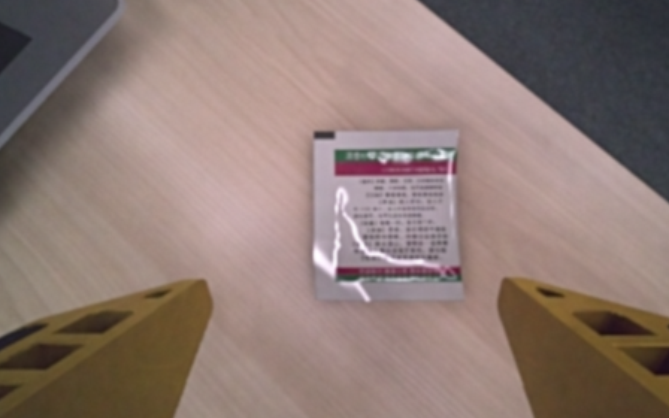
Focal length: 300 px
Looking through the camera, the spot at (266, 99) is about 150 mm away.
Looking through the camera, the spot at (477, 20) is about 753 mm away.
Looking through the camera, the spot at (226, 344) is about 157 mm away.
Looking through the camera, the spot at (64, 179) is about 162 mm away.
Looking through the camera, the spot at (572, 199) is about 137 mm away.
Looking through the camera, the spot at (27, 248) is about 165 mm away.
